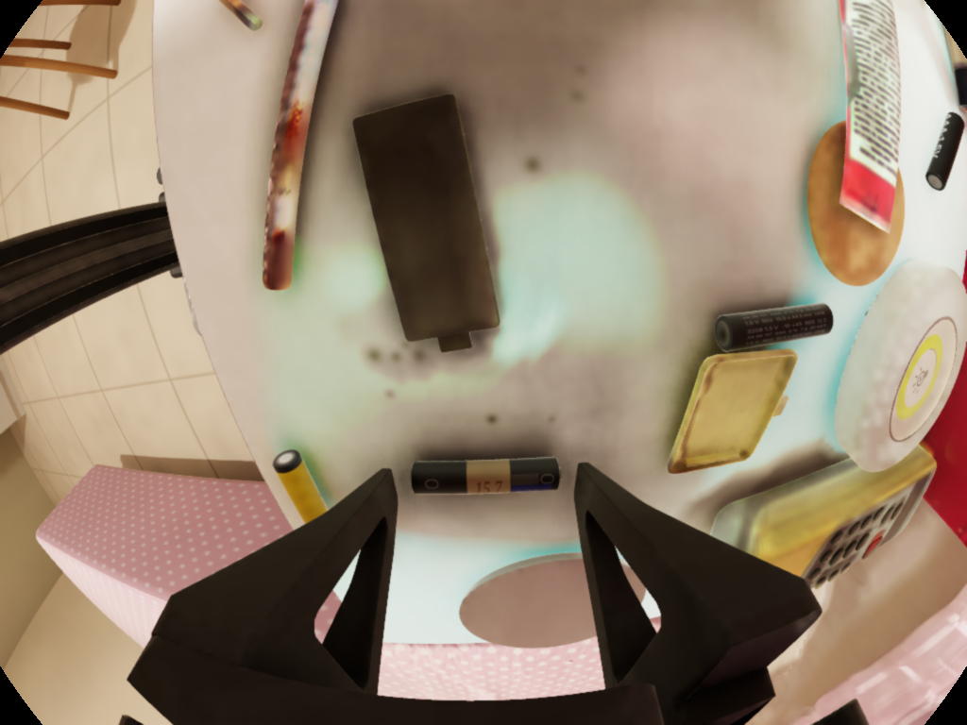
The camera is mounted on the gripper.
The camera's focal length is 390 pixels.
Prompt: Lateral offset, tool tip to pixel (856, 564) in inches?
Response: Right 15.2 inches.

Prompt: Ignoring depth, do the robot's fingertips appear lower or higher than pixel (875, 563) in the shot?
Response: Higher.

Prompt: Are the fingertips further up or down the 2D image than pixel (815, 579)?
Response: Up.

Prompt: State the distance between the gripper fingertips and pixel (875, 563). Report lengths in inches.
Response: 16.8 inches.

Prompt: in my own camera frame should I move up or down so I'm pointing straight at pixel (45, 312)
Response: Up.

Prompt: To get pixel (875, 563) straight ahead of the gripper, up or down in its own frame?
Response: Down.

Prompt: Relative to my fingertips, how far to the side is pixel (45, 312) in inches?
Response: Left 16.8 inches.

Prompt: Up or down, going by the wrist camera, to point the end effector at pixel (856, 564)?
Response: Down.

